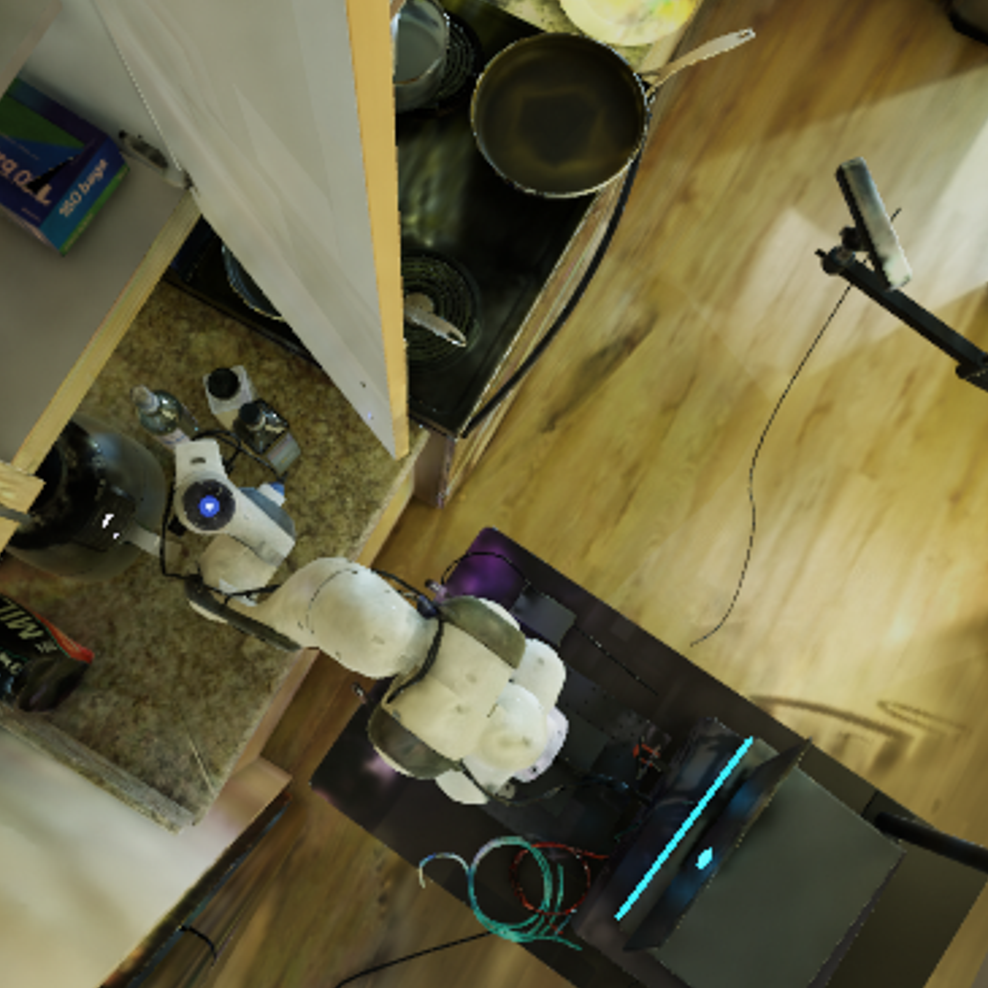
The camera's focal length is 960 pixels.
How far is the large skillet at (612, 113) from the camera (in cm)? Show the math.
Physical size ~ 23.9 cm
Opposite edges: (612, 49), (614, 181)
Apparent size = sqrt((614 - 612)**2 + (181 - 49)**2) = 132 px
Depth = focal length * physical size / apparent size = 960 * 23.9 / 132 = 173.8 cm
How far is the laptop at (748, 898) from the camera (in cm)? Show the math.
Physical size ~ 39.9 cm
Opposite edges: (688, 984), (826, 790)
Apparent size = sqrt((826 - 688)**2 + (984 - 790)**2) = 238 px
Depth = focal length * physical size / apparent size = 960 * 39.9 / 238 = 160.9 cm
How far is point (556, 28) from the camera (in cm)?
185.6
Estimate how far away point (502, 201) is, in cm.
175.3
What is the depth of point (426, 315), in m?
1.64
